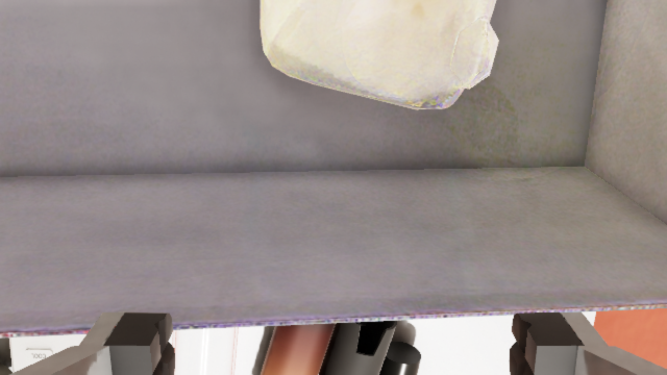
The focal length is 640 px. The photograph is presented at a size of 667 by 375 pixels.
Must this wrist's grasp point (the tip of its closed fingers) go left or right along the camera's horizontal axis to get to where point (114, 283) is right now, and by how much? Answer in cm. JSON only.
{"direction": "left", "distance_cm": 7.2}

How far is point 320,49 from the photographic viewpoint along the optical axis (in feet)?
0.776

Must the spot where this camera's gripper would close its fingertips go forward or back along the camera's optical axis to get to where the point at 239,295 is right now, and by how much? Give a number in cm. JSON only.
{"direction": "forward", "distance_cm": 5.0}

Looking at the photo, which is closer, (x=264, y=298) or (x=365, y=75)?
(x=264, y=298)

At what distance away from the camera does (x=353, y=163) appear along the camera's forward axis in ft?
1.003

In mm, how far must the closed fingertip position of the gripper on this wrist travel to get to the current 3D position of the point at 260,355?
164

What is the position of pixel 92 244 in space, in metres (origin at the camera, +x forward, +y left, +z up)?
(0.229, 0.086, -0.020)

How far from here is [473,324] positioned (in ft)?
1.016

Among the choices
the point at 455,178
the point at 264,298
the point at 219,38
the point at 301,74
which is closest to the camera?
the point at 264,298

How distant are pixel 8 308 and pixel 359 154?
166 mm

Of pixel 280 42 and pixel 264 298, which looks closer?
pixel 264 298

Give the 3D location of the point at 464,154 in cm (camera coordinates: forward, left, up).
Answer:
(31.2, -6.3, 1.6)

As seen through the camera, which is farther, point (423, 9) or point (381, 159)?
point (381, 159)

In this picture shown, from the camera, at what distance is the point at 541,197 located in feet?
0.925

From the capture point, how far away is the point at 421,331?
0.308 m

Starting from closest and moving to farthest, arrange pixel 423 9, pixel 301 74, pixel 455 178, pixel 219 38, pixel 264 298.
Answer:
pixel 264 298
pixel 423 9
pixel 301 74
pixel 219 38
pixel 455 178

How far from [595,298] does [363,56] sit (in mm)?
113

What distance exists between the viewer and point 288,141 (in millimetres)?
298

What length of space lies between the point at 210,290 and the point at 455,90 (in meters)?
0.116

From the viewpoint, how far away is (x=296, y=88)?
290mm

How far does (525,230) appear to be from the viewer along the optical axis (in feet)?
0.818

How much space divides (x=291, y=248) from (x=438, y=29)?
95 mm

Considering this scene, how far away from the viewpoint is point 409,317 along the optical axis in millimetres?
192

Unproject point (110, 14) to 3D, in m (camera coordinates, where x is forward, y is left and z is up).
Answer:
(0.270, 0.093, 0.073)

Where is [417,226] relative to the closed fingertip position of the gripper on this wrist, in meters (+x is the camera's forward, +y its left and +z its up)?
(0.101, -0.031, 0.020)

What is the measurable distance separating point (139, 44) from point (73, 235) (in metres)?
0.089
